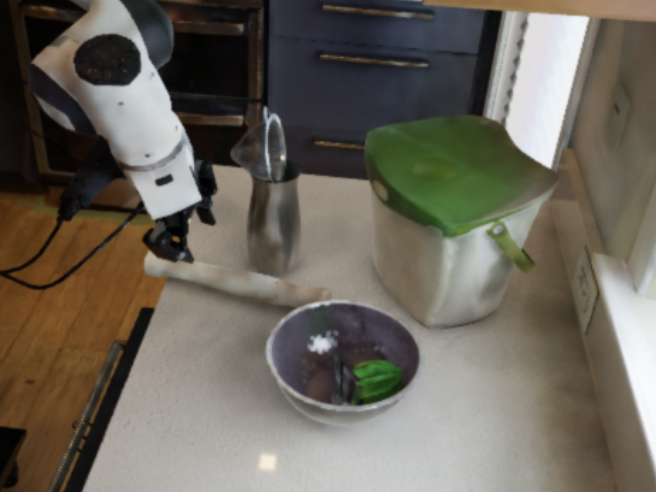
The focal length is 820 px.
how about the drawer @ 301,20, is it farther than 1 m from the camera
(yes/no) Yes.
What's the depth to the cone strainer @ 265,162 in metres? 1.155
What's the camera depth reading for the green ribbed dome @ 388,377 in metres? 1.044
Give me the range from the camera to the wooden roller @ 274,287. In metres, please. 1.193
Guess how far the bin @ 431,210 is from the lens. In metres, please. 1.056
